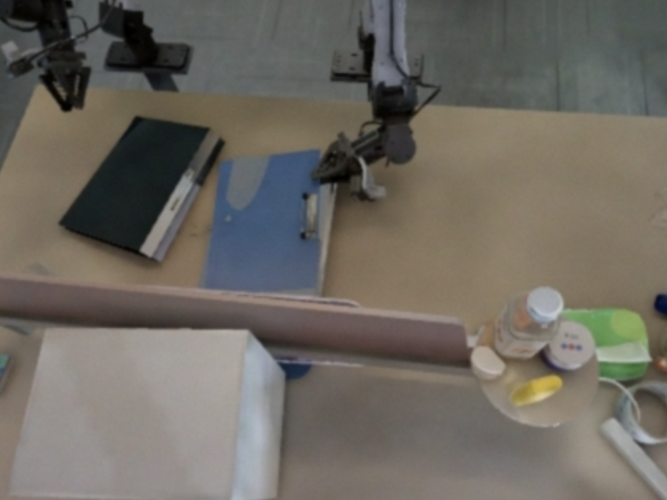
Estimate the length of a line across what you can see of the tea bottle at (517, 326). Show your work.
Physical size ≈ 7.1 cm
Endpoints: (501, 313), (544, 346)
Apparent size = √((544 - 501)² + (346 - 313)²) = 54 px
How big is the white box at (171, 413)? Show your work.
Physical size ≈ 36.9 cm
Endpoints: (27, 408), (281, 418)
Apparent size = √((281 - 27)² + (418 - 408)²) = 254 px
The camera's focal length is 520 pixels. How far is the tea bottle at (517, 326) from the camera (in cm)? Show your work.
Distance = focal length · physical size / apparent size = 520 · 7.1 / 54 = 68.4 cm
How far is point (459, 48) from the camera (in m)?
2.173
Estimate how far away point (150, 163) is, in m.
1.121
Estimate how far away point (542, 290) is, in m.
0.641
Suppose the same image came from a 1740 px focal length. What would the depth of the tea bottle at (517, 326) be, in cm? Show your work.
Distance = focal length · physical size / apparent size = 1740 · 7.1 / 54 = 228.8 cm
